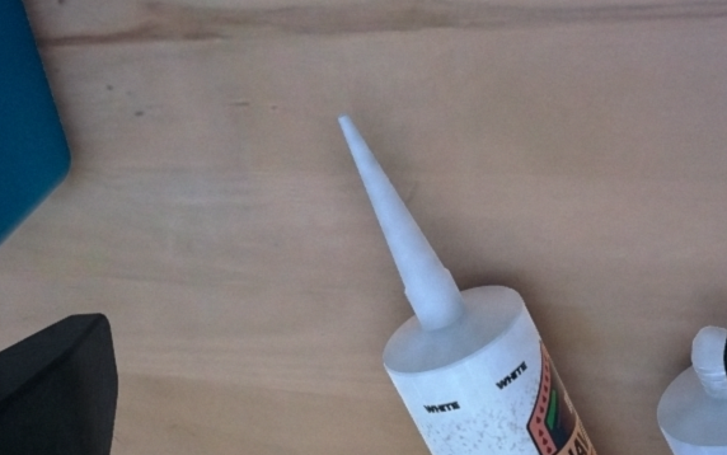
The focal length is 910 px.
How far does the spot at pixel column 533, row 390 lie from the point of view of this shot? Roughly 273 millimetres from the viewpoint.
Where along the depth axis is the spot at pixel column 575, row 379, counting from the camera? 309 millimetres or so.
what is distance of the orange silicone sealant tube at column 473, row 428 to the camera Maybe 271 millimetres.
Tell me how far into the scene the spot at pixel column 488, row 122 sits, measured from the camera. 278 millimetres, roughly.
Need to know the nearer one: the spot at pixel column 683, row 296 or the spot at pixel column 65, row 200. Should be the spot at pixel column 683, row 296.
